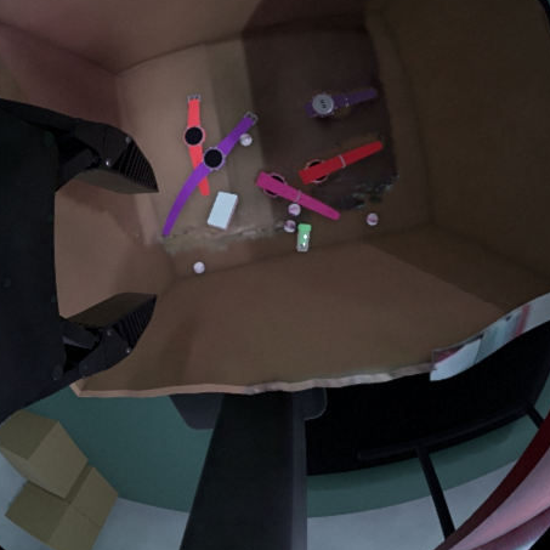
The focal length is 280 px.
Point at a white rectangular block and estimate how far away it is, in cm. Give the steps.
Pixel: (221, 209)
Opposite edges: (216, 228), (229, 193)
Size in pixels = sqrt((229 - 216)^2 + (228 - 193)^2) = 37 px
True size: about 5.8 cm
Depth = focal length * true size / size in pixels = 280 * 5.8 / 37 = 43.9 cm
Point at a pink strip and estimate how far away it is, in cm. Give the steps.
Pixel: (272, 188)
Opposite edges: (258, 177), (338, 217)
Size in pixels = sqrt((338 - 258)^2 + (217 - 177)^2) = 89 px
True size: about 14.1 cm
Depth = focal length * true size / size in pixels = 280 * 14.1 / 89 = 44.4 cm
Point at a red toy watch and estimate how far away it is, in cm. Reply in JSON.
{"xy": [192, 141], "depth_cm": 41.3}
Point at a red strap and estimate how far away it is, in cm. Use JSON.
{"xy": [318, 171], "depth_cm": 38.8}
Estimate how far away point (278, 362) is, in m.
0.21
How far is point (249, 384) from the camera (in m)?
0.19
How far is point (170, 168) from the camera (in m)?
0.44
